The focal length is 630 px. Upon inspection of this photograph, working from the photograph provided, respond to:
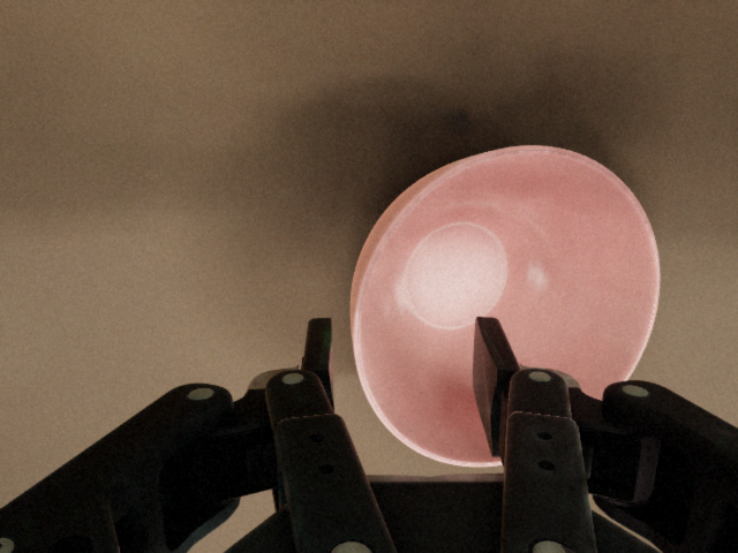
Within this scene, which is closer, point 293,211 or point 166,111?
point 166,111

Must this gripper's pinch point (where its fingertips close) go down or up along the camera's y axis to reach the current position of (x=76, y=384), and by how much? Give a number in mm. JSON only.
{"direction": "down", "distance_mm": 21}

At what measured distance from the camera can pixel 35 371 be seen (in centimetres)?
23.4

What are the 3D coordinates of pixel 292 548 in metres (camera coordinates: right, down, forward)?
(-0.011, 0.038, 0.088)

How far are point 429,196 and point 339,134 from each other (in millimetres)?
42

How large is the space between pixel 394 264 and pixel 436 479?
0.156 metres

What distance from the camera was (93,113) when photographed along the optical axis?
0.215m

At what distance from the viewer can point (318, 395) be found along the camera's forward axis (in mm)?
125

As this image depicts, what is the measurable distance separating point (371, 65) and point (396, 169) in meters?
0.041

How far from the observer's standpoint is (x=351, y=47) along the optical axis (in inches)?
9.19

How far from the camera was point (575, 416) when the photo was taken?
12.8 cm

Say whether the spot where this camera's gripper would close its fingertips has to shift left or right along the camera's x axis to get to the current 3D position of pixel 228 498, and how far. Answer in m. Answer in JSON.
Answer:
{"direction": "left", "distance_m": 0.038}

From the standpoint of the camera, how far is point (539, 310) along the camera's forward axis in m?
0.277

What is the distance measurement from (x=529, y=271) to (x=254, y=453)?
7.10 inches

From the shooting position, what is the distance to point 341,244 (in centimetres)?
25.5

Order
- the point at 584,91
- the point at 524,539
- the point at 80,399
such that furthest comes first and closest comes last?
1. the point at 584,91
2. the point at 80,399
3. the point at 524,539

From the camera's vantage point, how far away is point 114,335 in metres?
0.238

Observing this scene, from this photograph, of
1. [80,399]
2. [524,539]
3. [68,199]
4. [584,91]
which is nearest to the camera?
[524,539]

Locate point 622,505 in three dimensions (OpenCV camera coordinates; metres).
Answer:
(0.051, 0.046, 0.128)

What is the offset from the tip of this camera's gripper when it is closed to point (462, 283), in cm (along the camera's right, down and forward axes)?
(3.0, -1.7, 8.9)

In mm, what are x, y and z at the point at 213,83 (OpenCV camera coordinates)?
(-55, -68, 223)

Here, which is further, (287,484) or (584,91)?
(584,91)

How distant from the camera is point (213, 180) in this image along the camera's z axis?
0.233 metres

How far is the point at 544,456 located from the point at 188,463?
0.069 m

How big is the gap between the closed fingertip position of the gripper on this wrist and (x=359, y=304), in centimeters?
2.8

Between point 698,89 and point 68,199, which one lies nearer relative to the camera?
point 68,199
